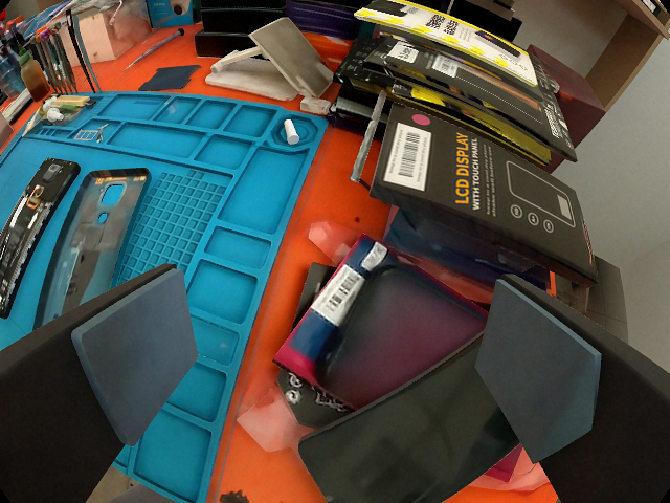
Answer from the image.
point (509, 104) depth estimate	0.157 metres
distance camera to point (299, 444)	0.116 metres
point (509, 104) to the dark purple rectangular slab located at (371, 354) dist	0.193 metres
